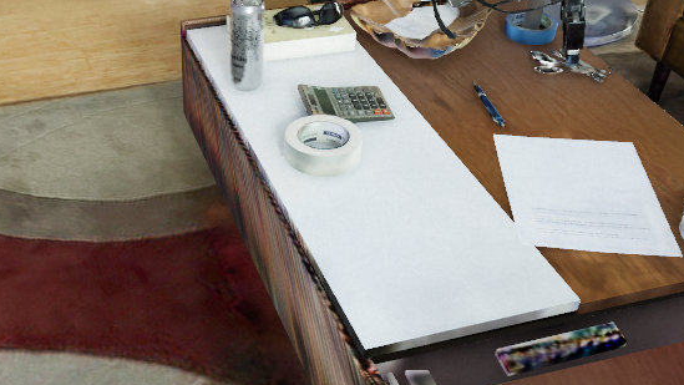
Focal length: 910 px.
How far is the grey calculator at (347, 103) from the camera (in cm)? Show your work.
Actual span ~ 14.2 cm
Edge pixels: (302, 102), (388, 105)
Span in pixels = sqrt((388 - 302)**2 + (105 - 102)**2) = 86 px
Distance from the camera = focal length * actual span / span in pixels = 910 * 14.2 / 86 = 150.3 cm
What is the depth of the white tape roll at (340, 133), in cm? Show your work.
Actual span ~ 11.4 cm
Edge pixels: (284, 145), (361, 145)
Span in pixels = 361 - 284 = 77 px
Distance from the camera = focal length * actual span / span in pixels = 910 * 11.4 / 77 = 134.7 cm
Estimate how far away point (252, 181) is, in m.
1.423
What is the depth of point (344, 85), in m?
1.565
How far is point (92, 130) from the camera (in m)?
2.189
